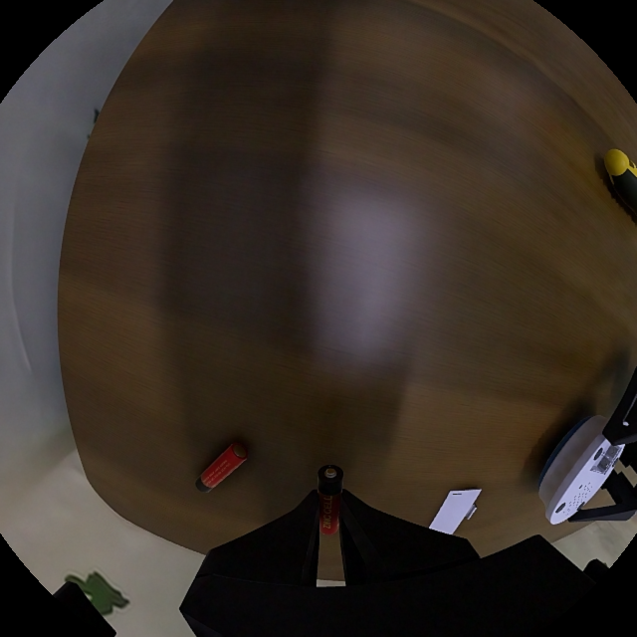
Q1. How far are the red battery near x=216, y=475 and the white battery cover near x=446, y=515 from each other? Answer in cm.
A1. Around 15.1 centimetres, point to point.

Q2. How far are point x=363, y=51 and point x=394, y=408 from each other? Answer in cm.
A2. Around 17.4 centimetres, point to point.

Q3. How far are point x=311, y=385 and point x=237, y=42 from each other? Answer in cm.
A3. Around 17.8 centimetres, point to point.

